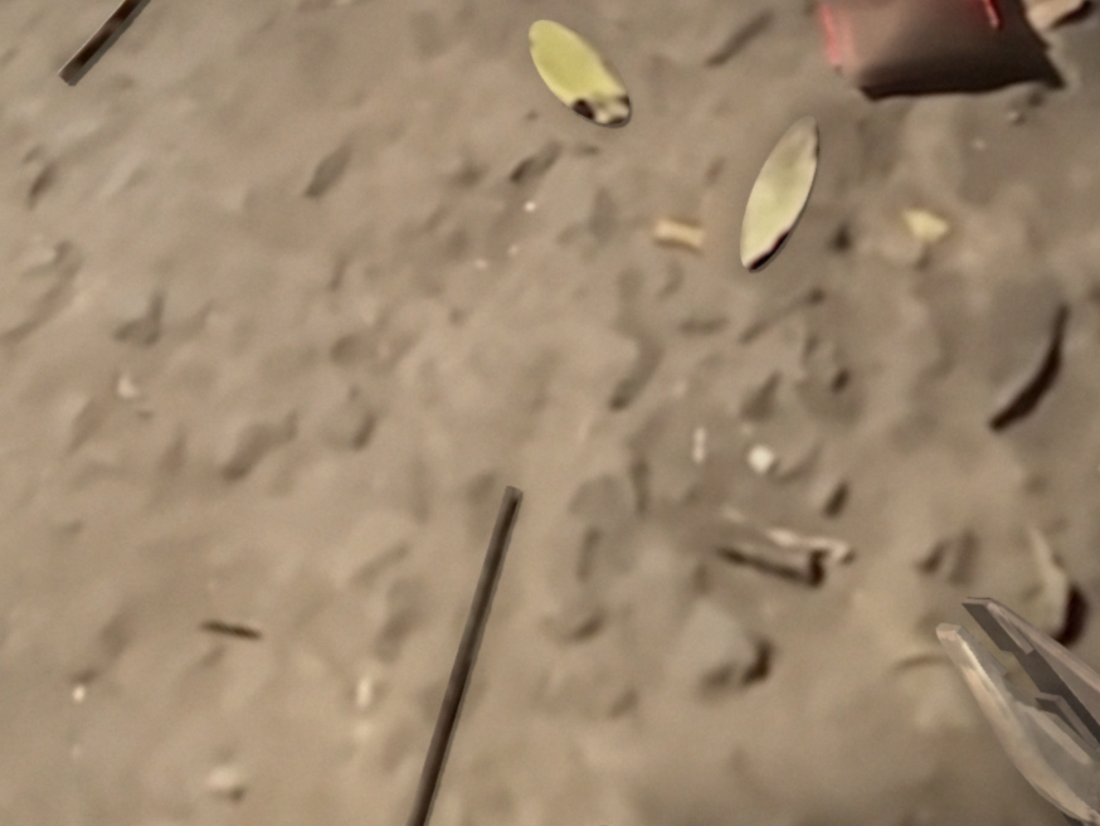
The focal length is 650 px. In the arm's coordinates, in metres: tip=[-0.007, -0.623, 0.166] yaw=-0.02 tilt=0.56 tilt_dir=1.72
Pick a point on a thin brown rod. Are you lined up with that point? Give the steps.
Thin brown rod: pixel (452, 693)
Spot straight below the gripper: (497, 704)
Offset right in the picture ≈ -0.013 m
Offset up in the picture ≈ 0.004 m
Picture right, in the arm's axes = (cos(yaw), sin(yaw)) = (cos(-0.02), sin(-0.02)) = (1.000, -0.020)
Picture up, in the arm's axes = (-sin(yaw), cos(yaw)) = (0.020, 1.000)
Move = offset right × picture right + offset up × picture up = -0.013 × (1.000, -0.020) + 0.004 × (0.020, 1.000) = (-0.013, 0.004) m
New position = tip + move = (-0.007, -0.623) + (-0.013, 0.004) = (-0.020, -0.619) m
Distance to move = √((-0.013)² + 0.004²) = 0.014 m
Lined up (within 0.02 m)? 0.014 < 0.02, so yes
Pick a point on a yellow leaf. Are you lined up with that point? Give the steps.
Yellow leaf: pixel (583, 83)
Spot straight below the gripper: (497, 704)
Offset right in the picture ≈ 0.034 m
Offset up in the picture ≈ 0.214 m
Picture right, in the arm's axes = (cos(yaw), sin(yaw)) = (cos(-0.02), sin(-0.02)) = (1.000, -0.020)
Picture up, in the arm's axes = (-sin(yaw), cos(yaw)) = (0.020, 1.000)
Move = offset right × picture right + offset up × picture up = 0.034 × (1.000, -0.020) + 0.214 × (0.020, 1.000) = (0.038, 0.213) m
New position = tip + move = (-0.007, -0.623) + (0.038, 0.213) = (0.031, -0.410) m
Distance to move = √(0.038² + 0.213²) = 0.216 m
Lined up (within 0.02 m)? 0.216 ≥ 0.02, so no
